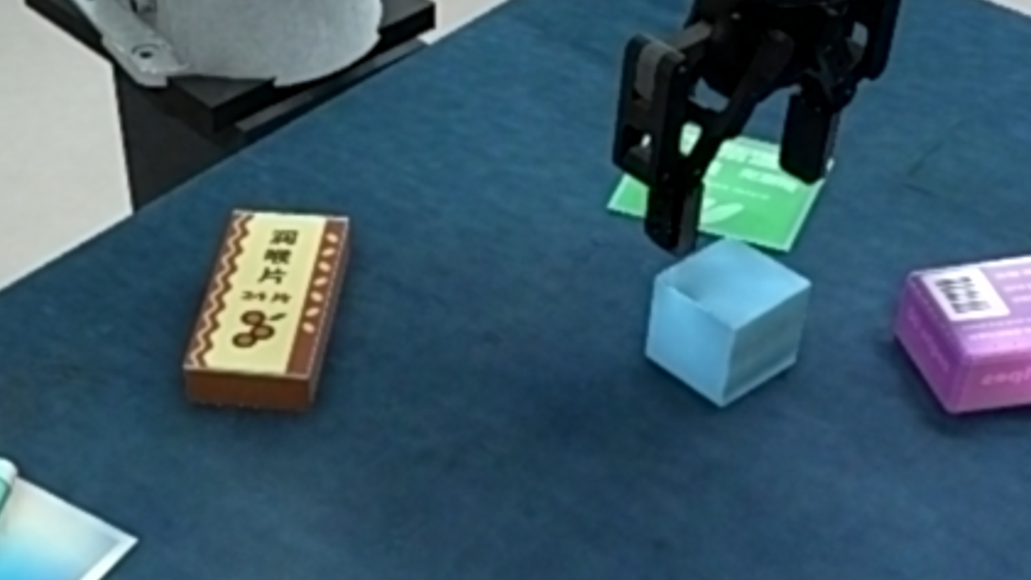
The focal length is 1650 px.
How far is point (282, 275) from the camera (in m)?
0.799
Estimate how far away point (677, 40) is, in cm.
62.4
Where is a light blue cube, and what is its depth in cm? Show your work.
Position in the image: (699, 321)
Endpoints: (686, 384), (764, 254)
Apparent span = √((764 - 686)² + (384 - 254)²) = 152 px
True span ≈ 6.8 cm
Distance = focal length · true span / apparent span = 1650 · 6.8 / 152 = 73.8 cm
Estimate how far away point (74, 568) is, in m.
0.696
